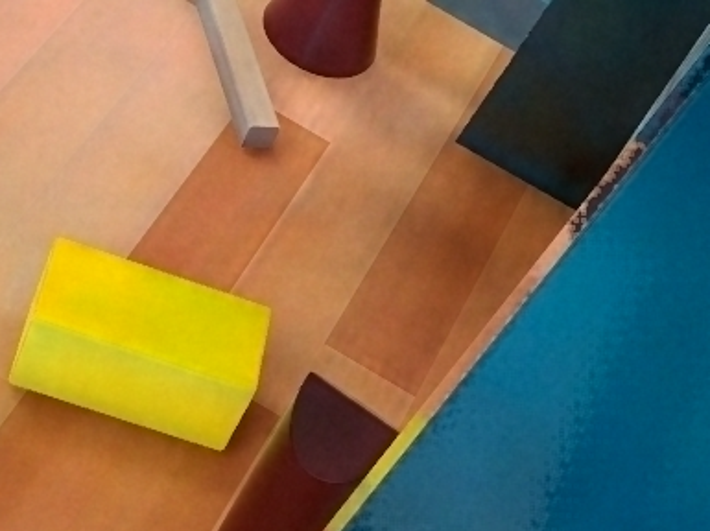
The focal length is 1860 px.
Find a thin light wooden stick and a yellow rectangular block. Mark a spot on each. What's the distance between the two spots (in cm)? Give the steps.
Thin light wooden stick: pixel (249, 93), depth ~ 56.2 cm
Yellow rectangular block: pixel (117, 365), depth ~ 46.7 cm
Offset in the image plane ~ 8.9 cm
Depth offset = 56.2 - 46.7 = 9.5 cm
Distance = sqrt(offset in the image plane**2 + depth offset**2) = sqrt(8.9**2 + 9.5**2) = 13.0 cm
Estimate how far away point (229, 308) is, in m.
0.480
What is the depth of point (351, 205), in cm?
56.2
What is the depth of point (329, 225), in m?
0.553
